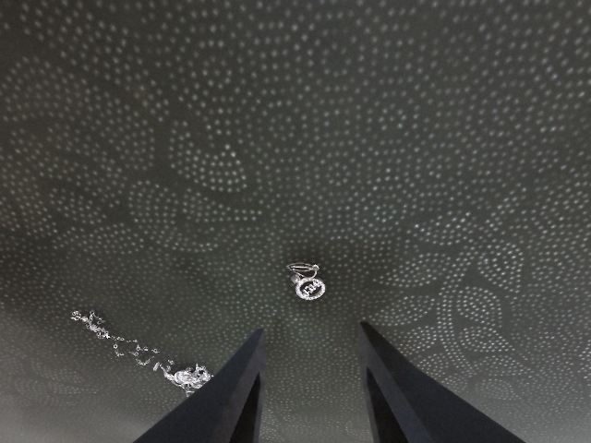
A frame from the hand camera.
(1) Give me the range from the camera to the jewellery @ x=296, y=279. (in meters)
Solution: ~0.121 meters.
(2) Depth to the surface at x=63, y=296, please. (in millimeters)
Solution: ~133 millimeters.
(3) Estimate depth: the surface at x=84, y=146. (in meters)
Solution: ~0.097 meters.
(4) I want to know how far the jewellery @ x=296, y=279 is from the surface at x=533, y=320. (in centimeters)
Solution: ~11.8 centimeters.
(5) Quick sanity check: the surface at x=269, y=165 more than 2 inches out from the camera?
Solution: Yes.
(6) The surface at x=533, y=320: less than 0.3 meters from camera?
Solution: Yes.
